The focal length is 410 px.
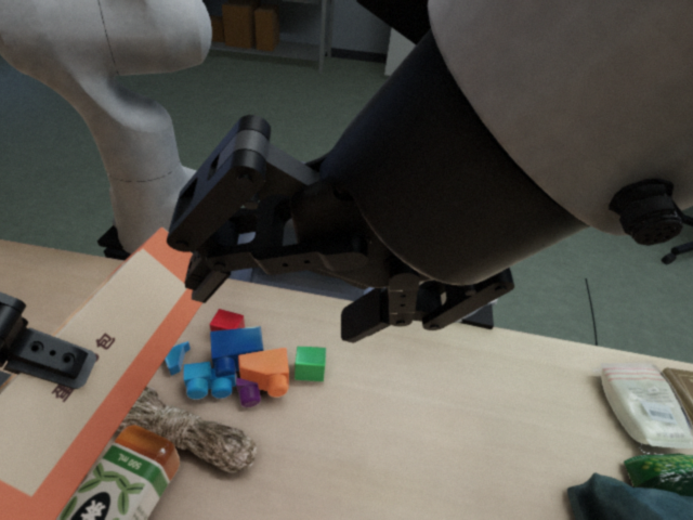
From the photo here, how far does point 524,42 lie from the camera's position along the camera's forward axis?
0.269 ft

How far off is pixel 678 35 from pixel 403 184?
0.202ft

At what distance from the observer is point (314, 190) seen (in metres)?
0.14

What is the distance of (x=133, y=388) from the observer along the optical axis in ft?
0.79

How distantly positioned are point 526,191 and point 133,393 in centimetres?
23.8

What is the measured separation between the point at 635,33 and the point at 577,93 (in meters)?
0.01

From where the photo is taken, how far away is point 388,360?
23.17 inches

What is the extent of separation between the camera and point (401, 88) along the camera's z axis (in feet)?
0.38

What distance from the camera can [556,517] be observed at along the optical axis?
1.514 ft

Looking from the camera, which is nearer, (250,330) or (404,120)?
(404,120)

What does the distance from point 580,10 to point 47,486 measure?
0.27 m

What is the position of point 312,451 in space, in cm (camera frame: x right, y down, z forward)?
(-4.0, 22.4, 48.4)

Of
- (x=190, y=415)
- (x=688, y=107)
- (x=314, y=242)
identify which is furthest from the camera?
(x=190, y=415)

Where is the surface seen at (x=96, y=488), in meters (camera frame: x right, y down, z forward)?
(-0.234, 0.214, 0.378)

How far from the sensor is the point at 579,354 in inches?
24.81

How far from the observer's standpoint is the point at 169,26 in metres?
0.50

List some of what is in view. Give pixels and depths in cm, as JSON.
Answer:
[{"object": "light blue block", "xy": [178, 355], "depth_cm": 53.8}, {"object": "blue building block", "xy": [223, 342], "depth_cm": 53.4}, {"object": "green block", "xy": [306, 362], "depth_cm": 52.6}, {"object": "orange block", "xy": [261, 363], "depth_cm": 51.8}, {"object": "plastic packet", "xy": [657, 419], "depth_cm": 52.1}]

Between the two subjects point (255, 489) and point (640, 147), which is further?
point (255, 489)
